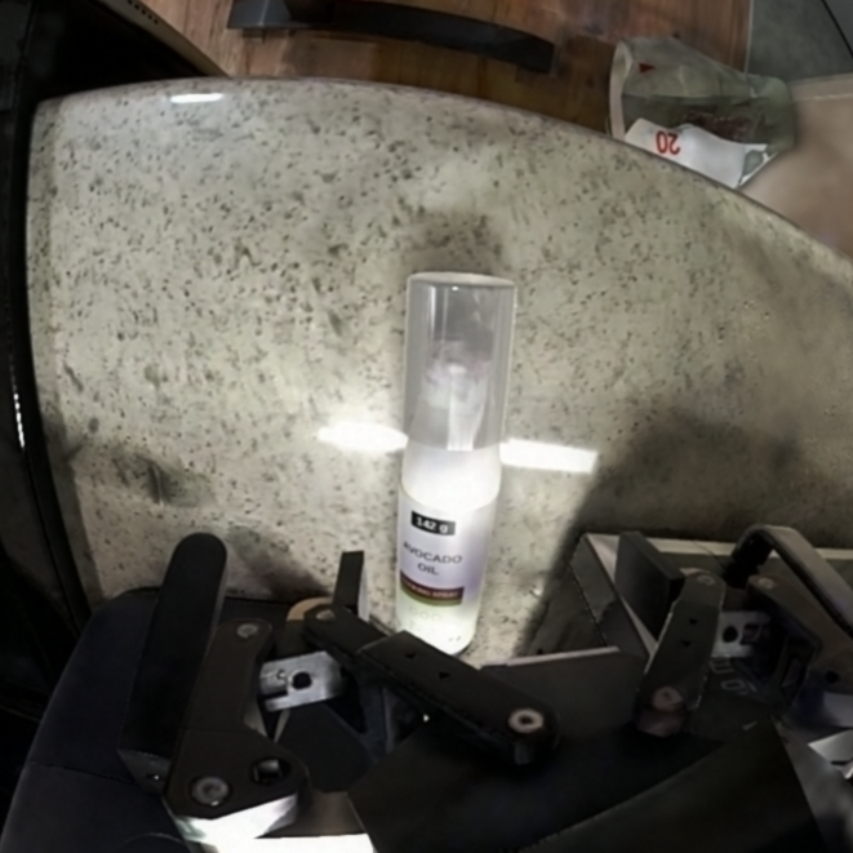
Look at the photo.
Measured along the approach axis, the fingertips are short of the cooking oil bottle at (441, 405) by 6.0 cm.
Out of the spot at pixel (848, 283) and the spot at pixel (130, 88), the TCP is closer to the spot at pixel (130, 88).
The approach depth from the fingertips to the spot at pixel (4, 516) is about 6.6 cm.
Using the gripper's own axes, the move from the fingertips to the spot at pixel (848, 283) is 29.0 cm to the right, 14.5 cm up and 9.3 cm forward.
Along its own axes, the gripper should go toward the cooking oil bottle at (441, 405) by 1.2 cm to the left and 4.5 cm up.
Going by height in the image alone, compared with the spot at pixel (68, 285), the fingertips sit lower.
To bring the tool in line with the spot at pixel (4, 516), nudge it left.
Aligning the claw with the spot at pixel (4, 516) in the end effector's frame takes 27.4 cm to the left and 1.2 cm down.
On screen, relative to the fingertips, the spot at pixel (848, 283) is higher.
